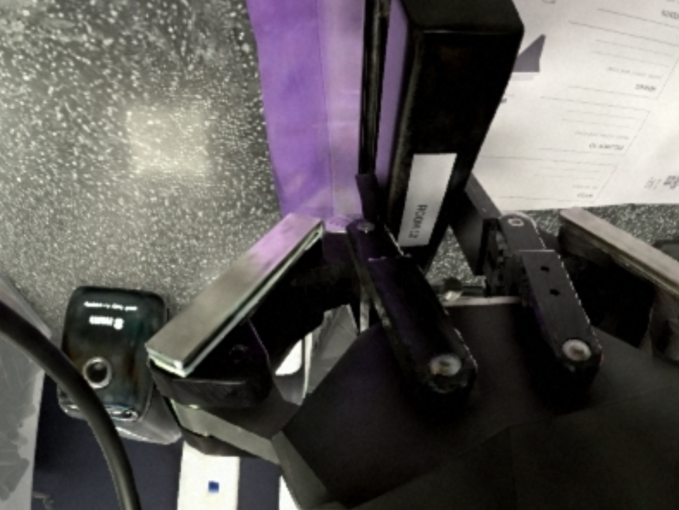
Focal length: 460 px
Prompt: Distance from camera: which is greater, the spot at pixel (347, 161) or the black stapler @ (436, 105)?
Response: The spot at pixel (347, 161).

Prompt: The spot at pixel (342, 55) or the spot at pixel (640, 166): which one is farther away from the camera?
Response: The spot at pixel (640, 166).

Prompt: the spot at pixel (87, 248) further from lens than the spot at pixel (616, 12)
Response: Yes.

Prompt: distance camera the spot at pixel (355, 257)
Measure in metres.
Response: Approx. 0.113 metres.

